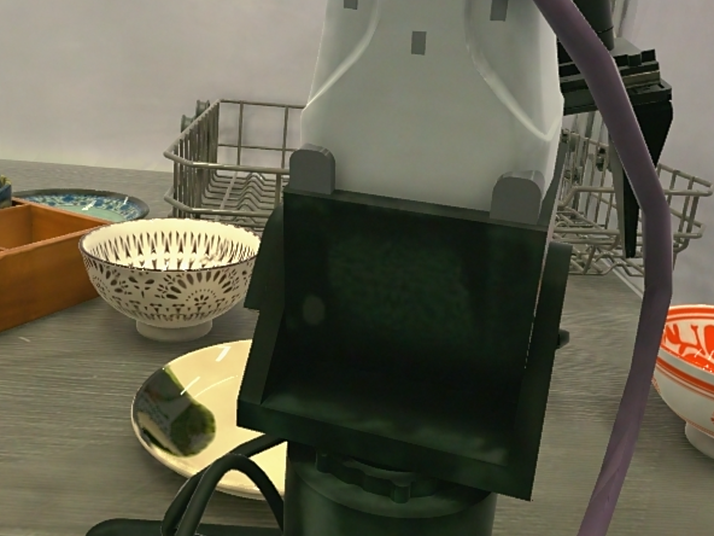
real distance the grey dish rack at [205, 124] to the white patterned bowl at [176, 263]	29.9 cm
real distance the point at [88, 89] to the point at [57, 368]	62.8 cm
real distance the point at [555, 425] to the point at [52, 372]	28.4 cm
